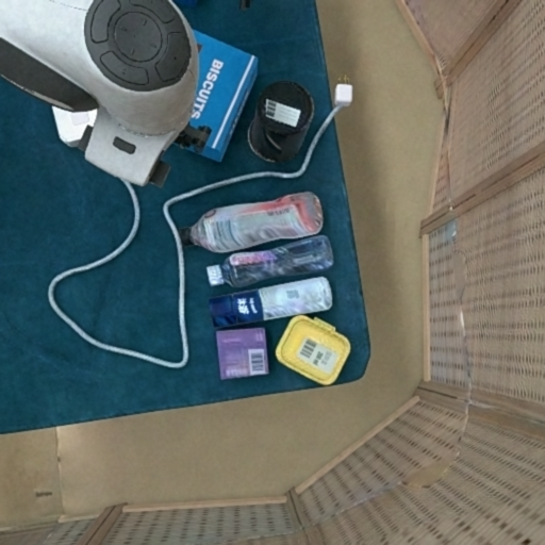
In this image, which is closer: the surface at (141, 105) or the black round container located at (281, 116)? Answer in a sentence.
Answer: Between the surface at (141, 105) and the black round container located at (281, 116), the one that comes first in depth is the surface at (141, 105).
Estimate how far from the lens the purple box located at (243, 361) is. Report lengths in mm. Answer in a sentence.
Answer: The camera sees the purple box located at (243, 361) at a depth of 711 mm.
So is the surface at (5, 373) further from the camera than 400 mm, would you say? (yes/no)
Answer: yes
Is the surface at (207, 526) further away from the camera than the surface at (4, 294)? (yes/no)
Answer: yes
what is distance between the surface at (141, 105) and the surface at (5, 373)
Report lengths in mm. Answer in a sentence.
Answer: A string stretched from the surface at (141, 105) to the surface at (5, 373) would measure 535 mm.
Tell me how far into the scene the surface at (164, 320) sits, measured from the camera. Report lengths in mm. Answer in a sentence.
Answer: The scene depth at the surface at (164, 320) is 747 mm.
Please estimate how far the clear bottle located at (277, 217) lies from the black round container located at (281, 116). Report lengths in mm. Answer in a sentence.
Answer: Taking depth into account, the clear bottle located at (277, 217) and the black round container located at (281, 116) are 142 mm apart.
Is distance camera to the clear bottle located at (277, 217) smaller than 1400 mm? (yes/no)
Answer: yes
